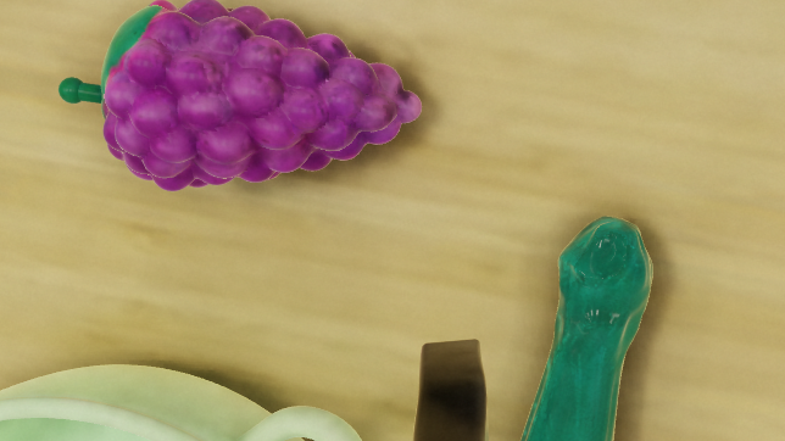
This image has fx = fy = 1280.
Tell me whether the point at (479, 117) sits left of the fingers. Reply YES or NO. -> YES
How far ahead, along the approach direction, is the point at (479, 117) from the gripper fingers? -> 177 mm
